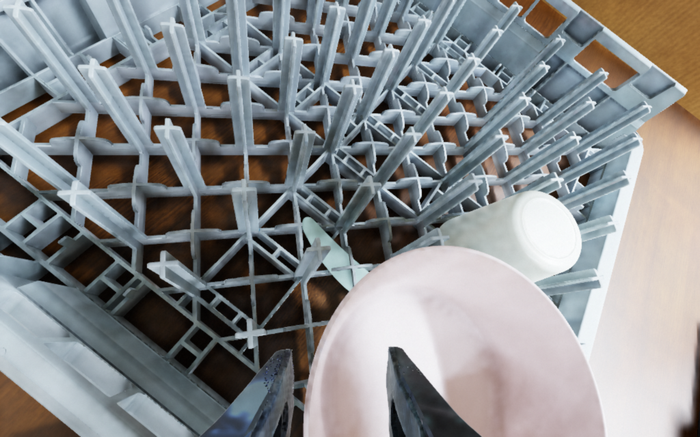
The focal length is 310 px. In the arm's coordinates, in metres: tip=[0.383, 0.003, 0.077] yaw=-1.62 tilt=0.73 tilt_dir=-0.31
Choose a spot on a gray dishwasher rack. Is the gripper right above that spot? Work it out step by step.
Gray dishwasher rack: at (63, 367)
Spot straight below the gripper: (321, 360)
Error right in the image ≈ -0.097 m
Error up in the image ≈ -0.002 m
Image right, in the arm's axes = (cos(yaw), sin(yaw)) = (cos(-1.62), sin(-1.62)) = (-0.049, -0.999)
Image up, in the arm's axes = (-sin(yaw), cos(yaw)) = (0.999, -0.049)
Move = error right × image right + error up × image up = -0.097 × (-0.049, -0.999) + (-0.002) × (0.999, -0.049) = (0.003, 0.097) m
Target = tip + move = (0.383, 0.003) + (0.003, 0.097) = (0.386, 0.100) m
Distance to move = √(0.003² + 0.097²) = 0.097 m
Lined up (within 0.02 m)? 0.097 ≥ 0.02, so no
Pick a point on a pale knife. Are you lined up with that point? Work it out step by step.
Pale knife: at (309, 227)
Spot straight below the gripper: (321, 360)
Error right in the image ≈ 0.005 m, after correcting for the viewing angle (in raw pixels, the point is left of the landing spot)
Error up in the image ≈ 0.087 m
Image right, in the arm's axes = (cos(yaw), sin(yaw)) = (cos(-1.62), sin(-1.62)) = (-0.049, -0.999)
Image up, in the arm's axes = (-sin(yaw), cos(yaw)) = (0.999, -0.049)
Move = error right × image right + error up × image up = 0.005 × (-0.049, -0.999) + 0.087 × (0.999, -0.049) = (0.087, -0.009) m
Target = tip + move = (0.383, 0.003) + (0.087, -0.009) = (0.470, -0.006) m
Distance to move = √(0.087² + (-0.009)²) = 0.087 m
Lined up (within 0.02 m)? 0.087 ≥ 0.02, so no
